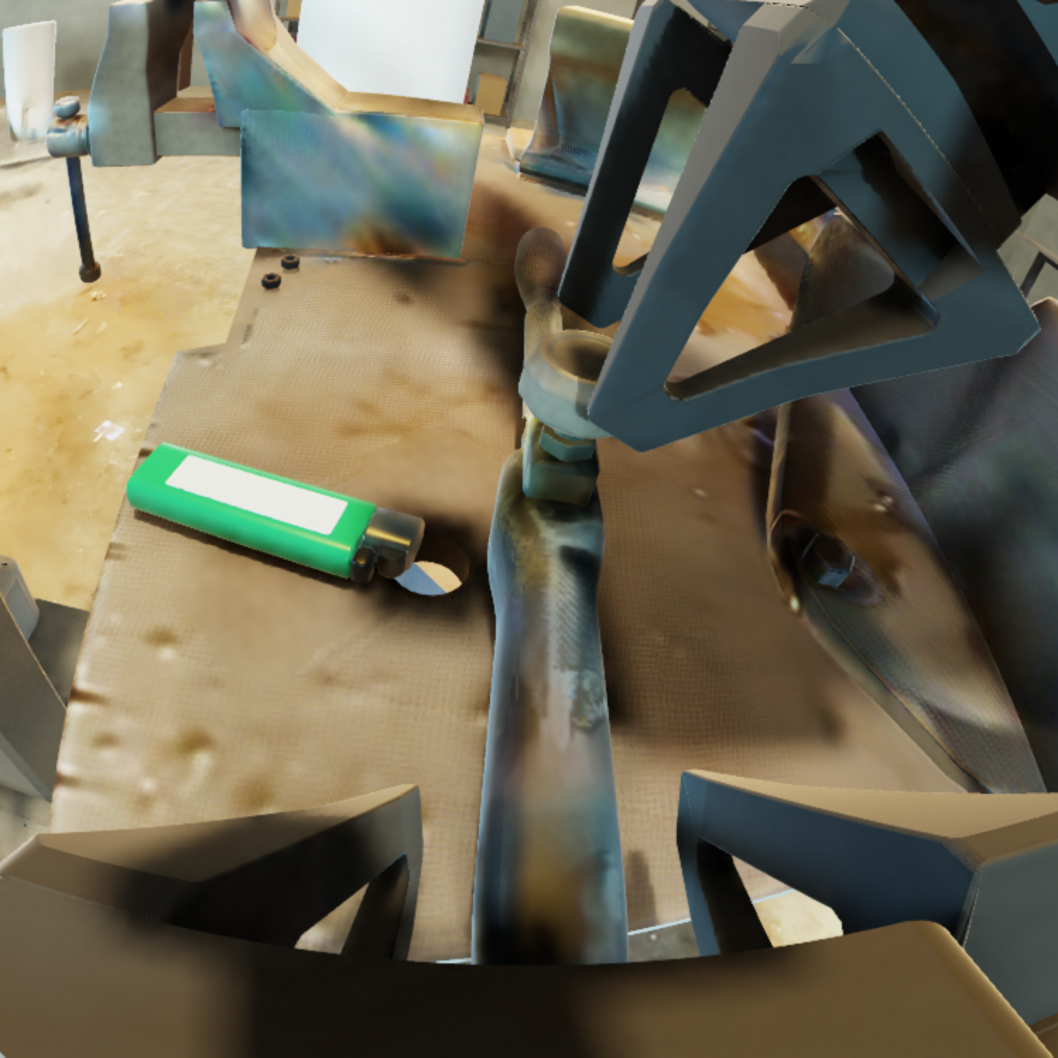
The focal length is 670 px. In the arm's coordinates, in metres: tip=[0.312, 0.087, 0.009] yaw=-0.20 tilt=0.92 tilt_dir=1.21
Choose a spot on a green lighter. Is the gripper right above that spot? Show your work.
Green lighter: at (288, 512)
Going straight down, the gripper lands at: (522, 855)
Error right in the picture ≈ -0.063 m
Error up in the picture ≈ 0.076 m
Picture right, in the arm's axes = (cos(yaw), sin(yaw)) = (cos(-0.20), sin(-0.20)) = (0.980, -0.199)
Picture up, in the arm's axes = (-sin(yaw), cos(yaw)) = (0.199, 0.980)
Move = error right × picture right + error up × picture up = -0.063 × (0.980, -0.199) + 0.076 × (0.199, 0.980) = (-0.047, 0.087) m
New position = tip + move = (0.312, 0.087) + (-0.047, 0.087) = (0.265, 0.174) m
Distance to move = √((-0.047)² + 0.087²) = 0.099 m
Lined up (within 0.02 m)? 0.099 ≥ 0.02, so no
